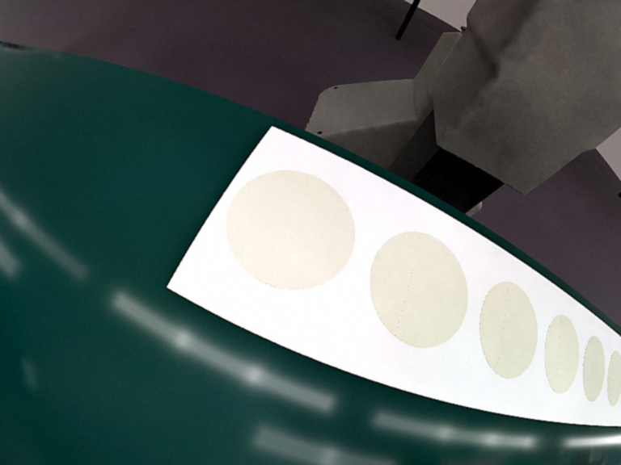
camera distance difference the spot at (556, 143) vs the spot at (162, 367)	17.0 cm.
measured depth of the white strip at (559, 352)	8.6 cm.
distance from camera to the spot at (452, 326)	8.0 cm.
